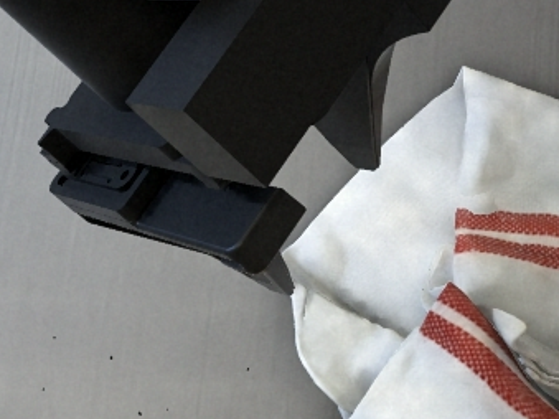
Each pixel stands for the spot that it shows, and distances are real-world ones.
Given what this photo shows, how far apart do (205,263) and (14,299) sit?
0.083 m

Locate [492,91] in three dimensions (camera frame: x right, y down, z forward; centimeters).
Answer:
(8.7, -4.9, 59.6)

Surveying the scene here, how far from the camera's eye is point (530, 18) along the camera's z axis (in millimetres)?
637

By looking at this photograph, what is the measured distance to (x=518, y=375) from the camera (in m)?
0.528

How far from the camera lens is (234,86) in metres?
0.279

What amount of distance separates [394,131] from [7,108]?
0.566 feet

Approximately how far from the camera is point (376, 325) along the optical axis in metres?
0.566

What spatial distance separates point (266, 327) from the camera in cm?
59.8

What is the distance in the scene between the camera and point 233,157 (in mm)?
281

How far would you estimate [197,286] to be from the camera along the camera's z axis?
0.605 metres

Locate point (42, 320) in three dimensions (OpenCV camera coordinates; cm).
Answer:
(-10.0, 4.7, 60.4)

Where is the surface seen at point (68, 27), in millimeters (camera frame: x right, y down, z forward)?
(-52, -45, 348)

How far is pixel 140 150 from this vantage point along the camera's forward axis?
359mm

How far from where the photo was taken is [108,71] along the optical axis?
1.174 feet

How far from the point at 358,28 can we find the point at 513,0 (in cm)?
36.2
